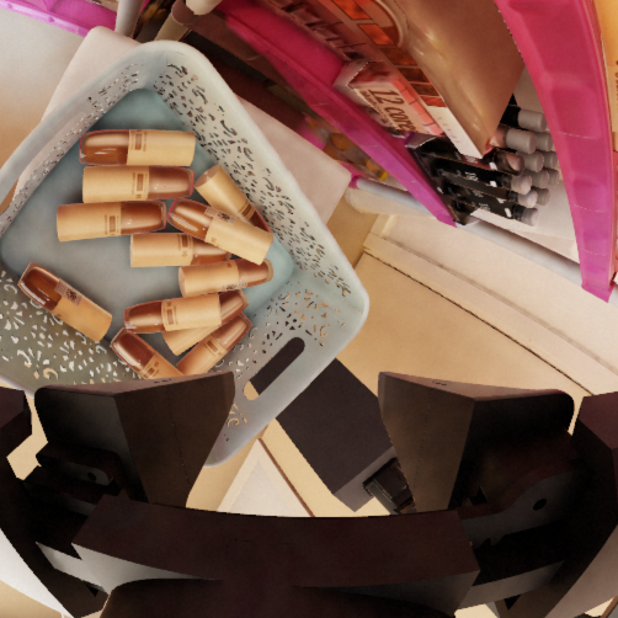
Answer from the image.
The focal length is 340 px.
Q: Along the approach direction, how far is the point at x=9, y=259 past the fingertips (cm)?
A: 7.2cm
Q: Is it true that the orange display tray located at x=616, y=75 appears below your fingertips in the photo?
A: no
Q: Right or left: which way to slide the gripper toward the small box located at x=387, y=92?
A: right
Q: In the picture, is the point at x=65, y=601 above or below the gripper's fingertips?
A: below
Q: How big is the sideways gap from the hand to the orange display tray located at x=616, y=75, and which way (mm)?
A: 167mm to the right
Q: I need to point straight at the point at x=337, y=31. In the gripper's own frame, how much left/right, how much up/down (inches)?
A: 0.9in to the right, 10.6in up
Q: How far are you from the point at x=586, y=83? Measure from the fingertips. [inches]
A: 8.3in
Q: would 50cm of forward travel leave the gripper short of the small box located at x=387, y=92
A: no
